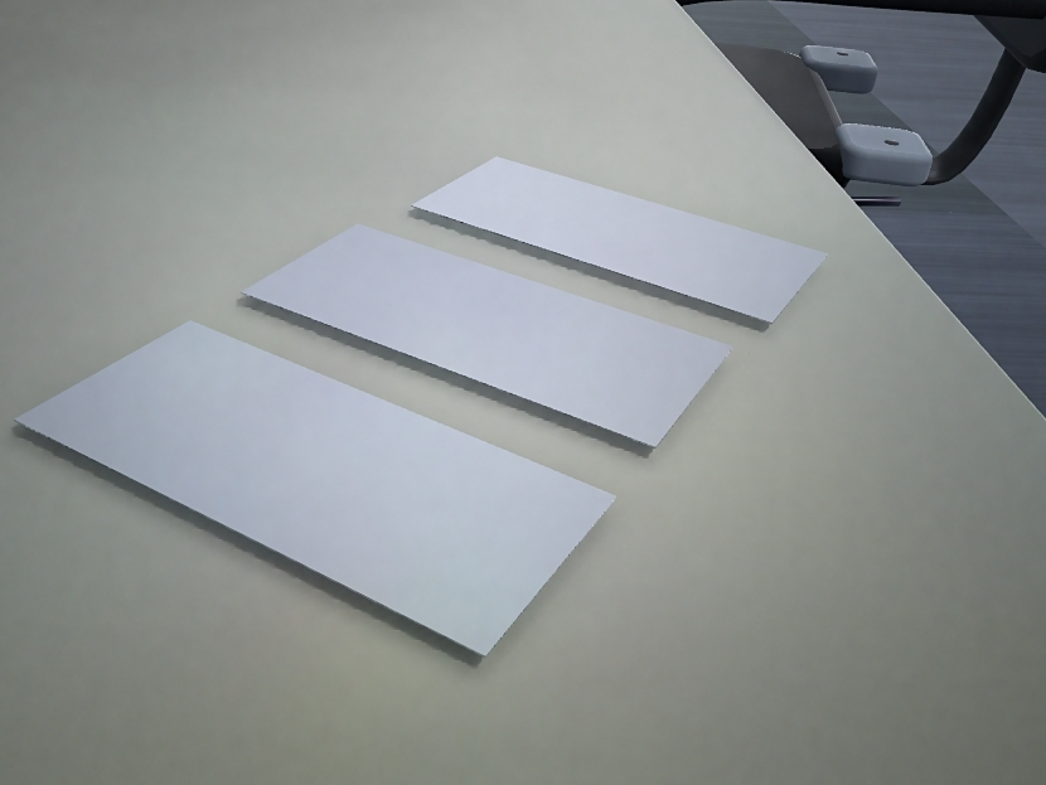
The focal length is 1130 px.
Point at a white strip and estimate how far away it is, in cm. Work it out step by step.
Location: (541, 216)
Edge pixels: (447, 185), (800, 288)
Size in pixels = √((800 − 447)² + (288 − 185)²) = 368 px
Actual size ≈ 7.5 cm
Depth = focal length × actual size ÷ size in pixels = 1130 × 7.5 ÷ 368 = 23.0 cm
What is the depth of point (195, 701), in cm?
12.0
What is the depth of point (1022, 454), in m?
0.17
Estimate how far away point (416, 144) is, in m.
0.26
